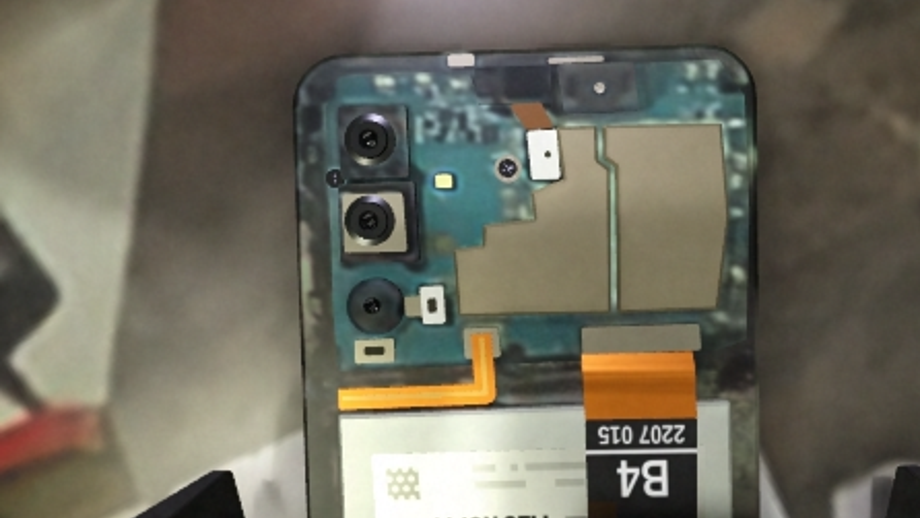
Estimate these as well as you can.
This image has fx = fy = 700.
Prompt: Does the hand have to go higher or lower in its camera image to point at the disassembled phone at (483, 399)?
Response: Should be up.

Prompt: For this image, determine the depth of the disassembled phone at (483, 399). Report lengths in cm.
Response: Roughly 11.0 cm.

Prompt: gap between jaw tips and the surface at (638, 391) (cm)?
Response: Close to 2.0 cm.

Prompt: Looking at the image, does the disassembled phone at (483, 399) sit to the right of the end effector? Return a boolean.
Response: False

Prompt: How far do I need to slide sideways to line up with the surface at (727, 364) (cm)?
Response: 2.7 cm right or so.

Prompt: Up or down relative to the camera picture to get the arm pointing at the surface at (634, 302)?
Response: Go up.

